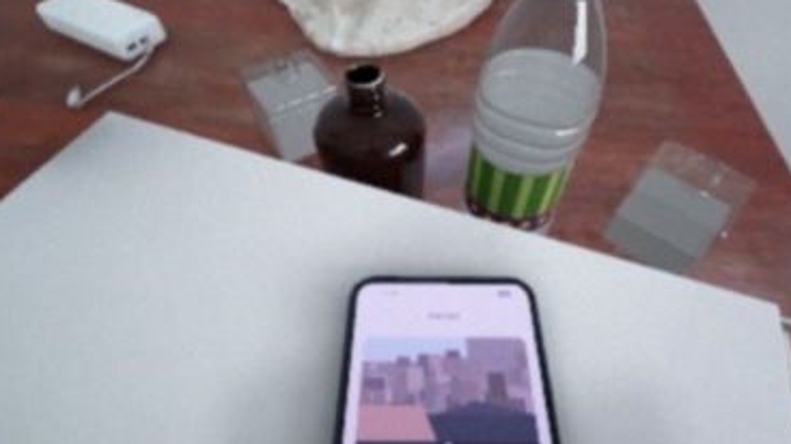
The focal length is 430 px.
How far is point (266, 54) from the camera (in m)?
0.515
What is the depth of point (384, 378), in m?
0.152
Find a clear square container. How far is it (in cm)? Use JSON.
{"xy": [673, 233], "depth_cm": 30.2}
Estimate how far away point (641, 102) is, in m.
0.467
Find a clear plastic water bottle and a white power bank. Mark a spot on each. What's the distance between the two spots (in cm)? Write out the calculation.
Clear plastic water bottle: at (520, 134), depth: about 21.7 cm
White power bank: at (121, 42), depth: about 48.4 cm
Offset in the image plane: about 41.9 cm
Depth offset = 48.4 - 21.7 = 26.7 cm
Total distance = sqrt(offset in the image plane^2 + depth offset^2) = sqrt(41.9^2 + 26.7^2) = 49.7 cm
